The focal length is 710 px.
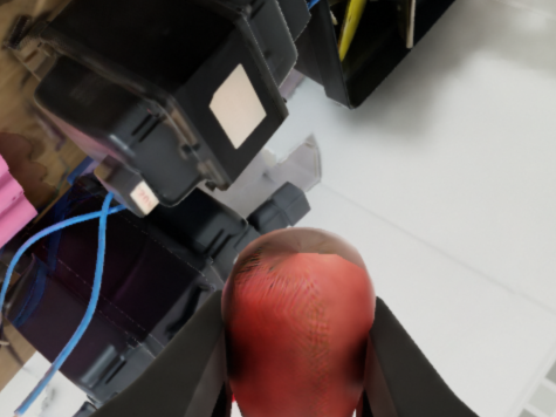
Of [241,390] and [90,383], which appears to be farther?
[90,383]

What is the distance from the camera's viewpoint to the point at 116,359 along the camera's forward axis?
433 millimetres

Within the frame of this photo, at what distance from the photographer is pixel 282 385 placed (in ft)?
0.311

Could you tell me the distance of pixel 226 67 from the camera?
391 millimetres

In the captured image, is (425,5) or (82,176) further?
(425,5)

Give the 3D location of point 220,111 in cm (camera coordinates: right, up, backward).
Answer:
(-3.3, 5.5, -40.5)

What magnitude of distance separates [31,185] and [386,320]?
423mm

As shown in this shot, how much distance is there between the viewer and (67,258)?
46.4cm

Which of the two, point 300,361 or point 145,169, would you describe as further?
point 145,169

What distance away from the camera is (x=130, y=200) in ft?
1.302

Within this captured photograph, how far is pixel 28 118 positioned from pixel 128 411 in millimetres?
415

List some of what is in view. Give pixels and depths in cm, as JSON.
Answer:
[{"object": "black transformer", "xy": [160, 54], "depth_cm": 38.5}, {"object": "short red screwdriver", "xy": [323, 282], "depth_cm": 9.2}]

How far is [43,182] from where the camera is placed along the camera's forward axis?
0.488 metres

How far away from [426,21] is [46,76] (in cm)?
32.7

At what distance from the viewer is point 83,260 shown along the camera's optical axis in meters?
0.460

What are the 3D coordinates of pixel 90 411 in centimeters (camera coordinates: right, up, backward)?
(-12.0, -13.0, -45.1)

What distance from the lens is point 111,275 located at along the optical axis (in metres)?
0.449

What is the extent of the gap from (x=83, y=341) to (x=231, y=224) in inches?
4.68
